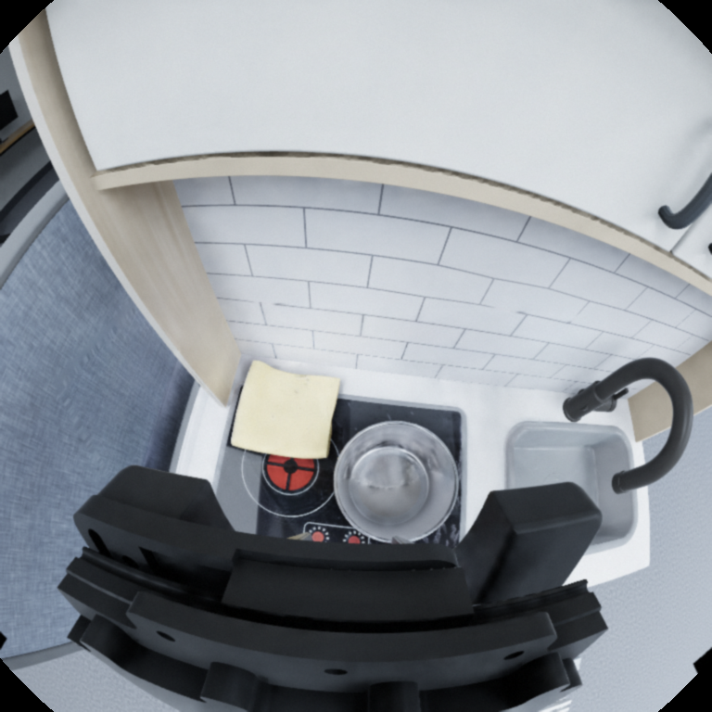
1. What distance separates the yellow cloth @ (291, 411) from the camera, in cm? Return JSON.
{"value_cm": 34.6}
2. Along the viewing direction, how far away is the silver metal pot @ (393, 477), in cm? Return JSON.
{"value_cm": 32.5}
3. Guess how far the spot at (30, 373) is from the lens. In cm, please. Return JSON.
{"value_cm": 16.8}
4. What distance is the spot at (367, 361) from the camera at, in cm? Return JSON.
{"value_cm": 37.1}
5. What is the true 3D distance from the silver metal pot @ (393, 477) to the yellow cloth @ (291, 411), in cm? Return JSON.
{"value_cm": 13.2}
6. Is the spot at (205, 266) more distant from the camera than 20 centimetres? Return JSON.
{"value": true}
